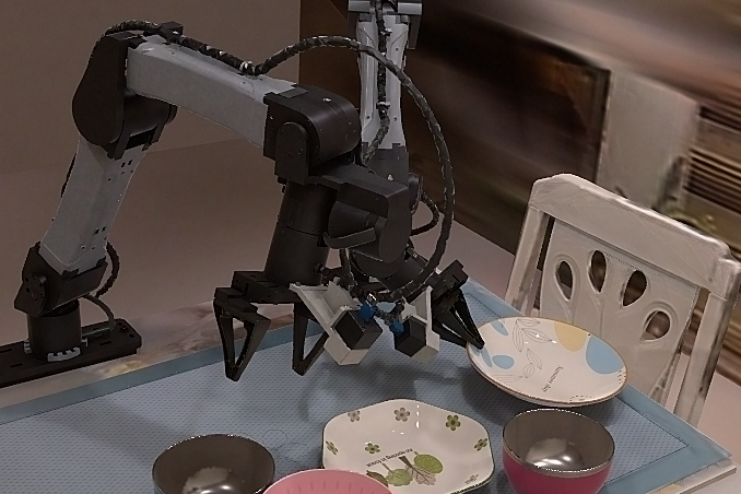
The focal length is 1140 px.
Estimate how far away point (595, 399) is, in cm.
133.4
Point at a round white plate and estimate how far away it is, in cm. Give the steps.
Location: (597, 375)
Edges: (466, 345), (627, 378)
Size in pixels = √((627 − 466)² + (378 − 345)²) = 164 px
True size ≈ 19.8 cm
Distance from the camera = focal length × true size / size in pixels = 1140 × 19.8 / 164 = 137.6 cm
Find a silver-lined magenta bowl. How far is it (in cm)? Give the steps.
Location: (555, 473)
Edges: (501, 451), (610, 467)
Size in pixels = √((610 − 501)² + (467 − 451)²) = 110 px
True size ≈ 11.4 cm
Distance from the camera = focal length × true size / size in pixels = 1140 × 11.4 / 110 = 118.1 cm
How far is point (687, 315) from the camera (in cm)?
152.0
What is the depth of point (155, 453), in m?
1.245
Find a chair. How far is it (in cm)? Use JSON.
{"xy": [579, 219], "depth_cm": 164.3}
